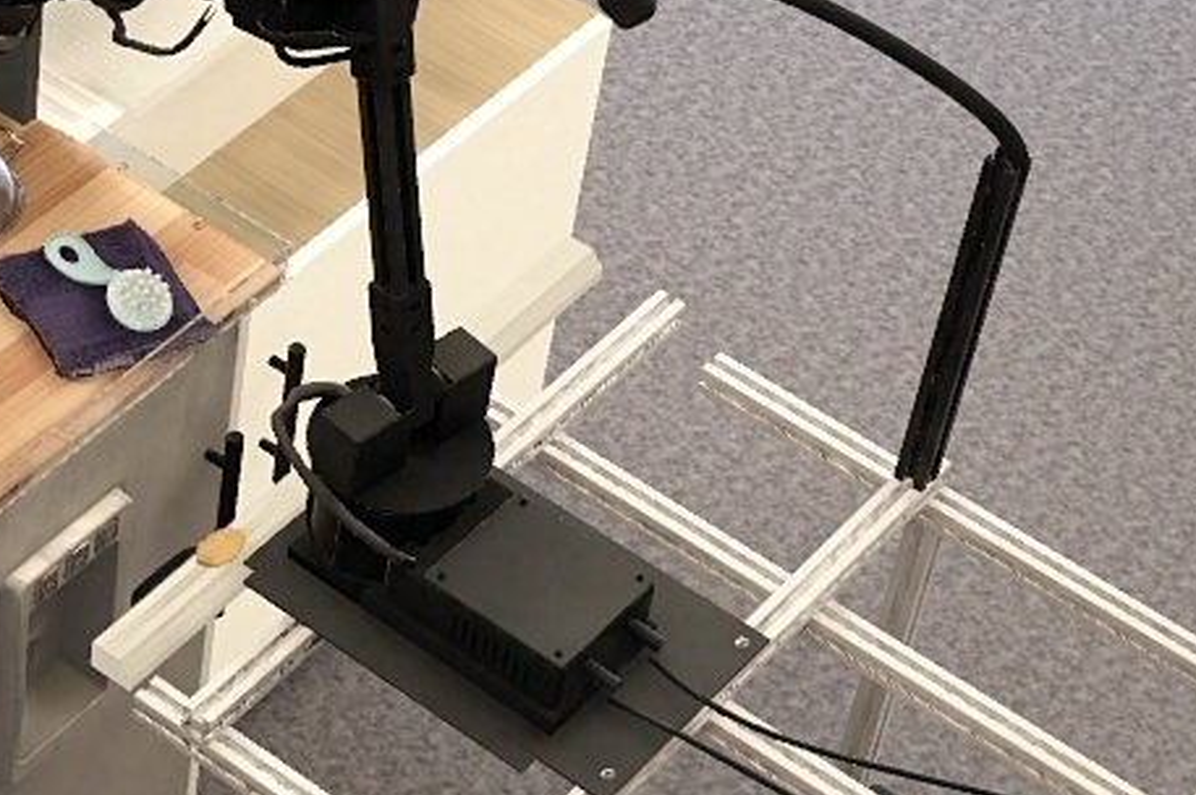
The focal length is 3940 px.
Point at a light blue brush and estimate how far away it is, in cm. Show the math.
Location: (134, 304)
Endpoints: (44, 251), (169, 314)
Size in the image = √((169 − 44)² + (314 − 251)²) = 140 px
Physical size ≈ 8.9 cm
Distance from the camera = focal length × physical size / size in the image = 3940 × 8.9 / 140 = 250.5 cm
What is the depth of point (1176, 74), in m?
3.575
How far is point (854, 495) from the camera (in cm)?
317.1
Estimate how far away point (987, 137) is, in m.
3.496
